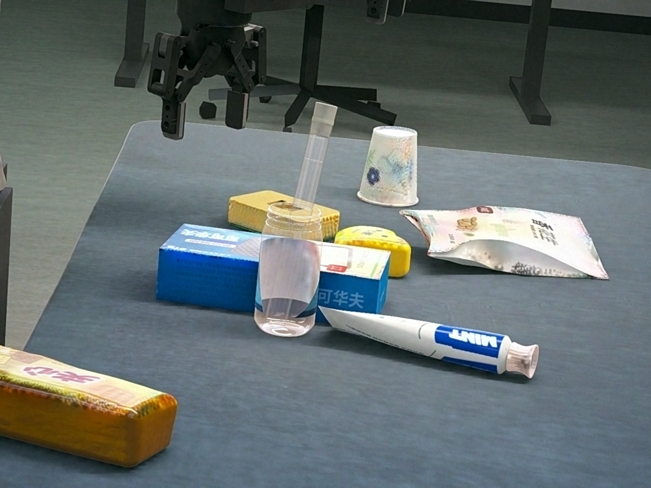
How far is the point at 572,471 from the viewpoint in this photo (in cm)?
149.5

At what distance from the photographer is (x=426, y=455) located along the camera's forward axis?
1500mm

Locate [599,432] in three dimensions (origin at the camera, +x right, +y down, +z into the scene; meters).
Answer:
(0.232, 0.159, 1.584)

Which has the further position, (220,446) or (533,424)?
(533,424)

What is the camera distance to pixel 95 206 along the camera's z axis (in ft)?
6.906

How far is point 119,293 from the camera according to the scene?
5.957ft

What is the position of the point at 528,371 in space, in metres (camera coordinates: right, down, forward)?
(0.182, 0.114, 1.676)

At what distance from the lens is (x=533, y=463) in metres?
1.504

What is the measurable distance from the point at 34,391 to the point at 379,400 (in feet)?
1.063

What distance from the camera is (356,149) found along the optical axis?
2.488 m

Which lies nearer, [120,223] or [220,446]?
[220,446]

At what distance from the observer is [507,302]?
6.257 ft

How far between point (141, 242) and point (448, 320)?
35.9 cm

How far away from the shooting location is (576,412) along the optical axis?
162.5 centimetres

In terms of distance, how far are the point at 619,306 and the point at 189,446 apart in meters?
0.623

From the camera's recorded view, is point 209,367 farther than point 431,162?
No

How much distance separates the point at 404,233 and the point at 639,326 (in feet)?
1.132
